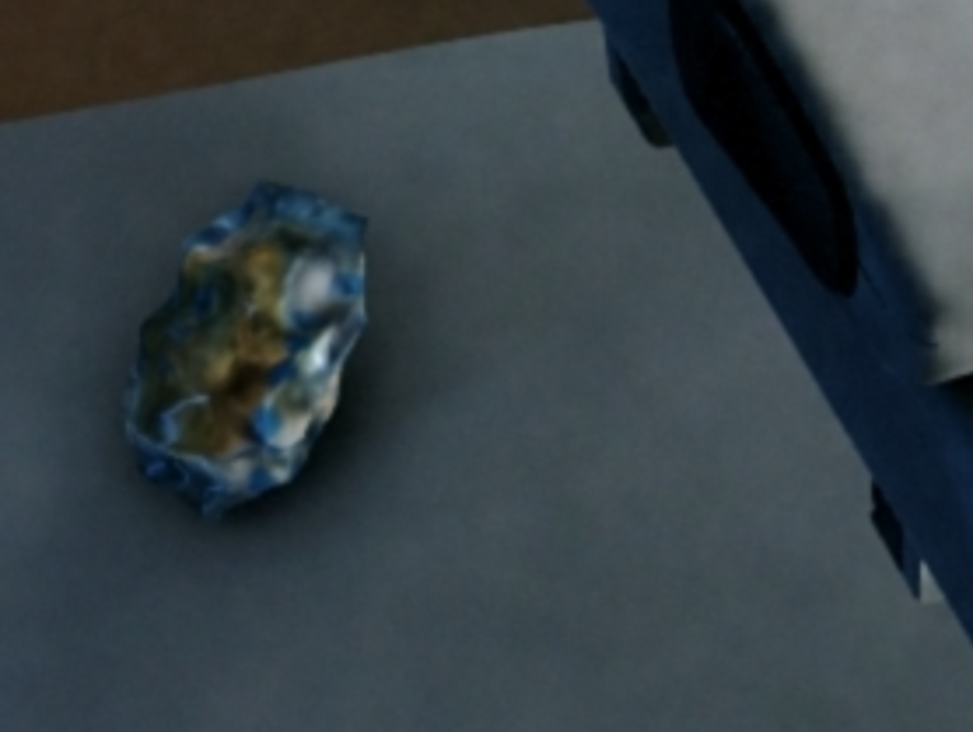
Looking at the crumpled bag, how wide is it, in metres? -> 0.043
what depth is the crumpled bag at
Give it in metres. -> 0.476
Give the true size of the crumpled bag along its longest axis. Give it in metres. -> 0.074
